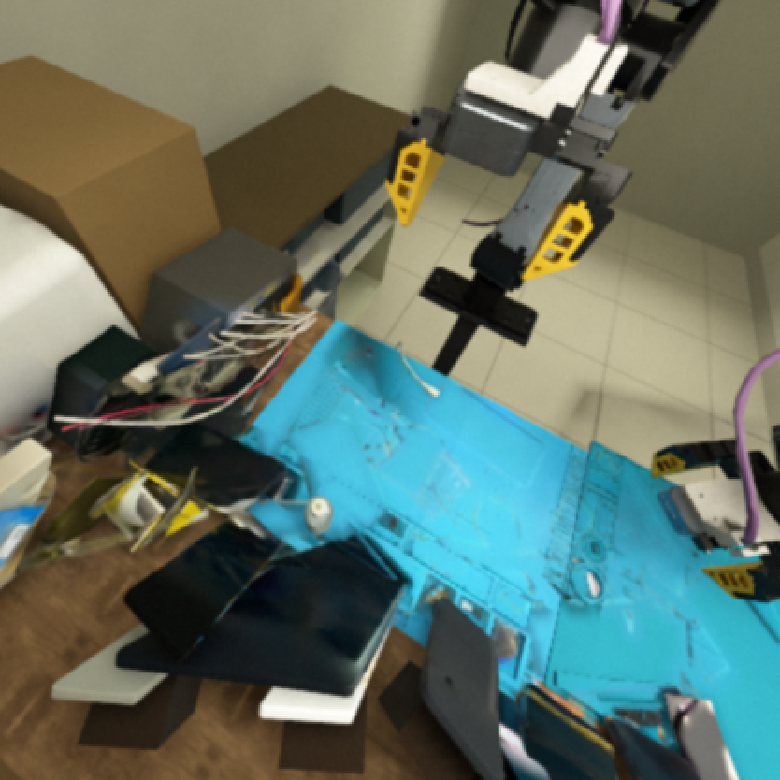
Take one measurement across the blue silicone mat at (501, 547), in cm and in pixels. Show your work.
Physical span ≈ 17.6 cm
Opposite edges: (426, 516), (566, 574)
Span in the image = √((566 - 426)² + (574 - 516)²) = 152 px
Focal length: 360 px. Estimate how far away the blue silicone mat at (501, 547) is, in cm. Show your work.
Depth = focal length × physical span / span in the image = 360 × 17.6 / 152 = 41.7 cm
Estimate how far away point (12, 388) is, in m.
0.368
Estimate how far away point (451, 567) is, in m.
0.425
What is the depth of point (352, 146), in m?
1.026
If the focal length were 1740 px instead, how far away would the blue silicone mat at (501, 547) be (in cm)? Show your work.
Depth = focal length × physical span / span in the image = 1740 × 17.6 / 152 = 201.5 cm
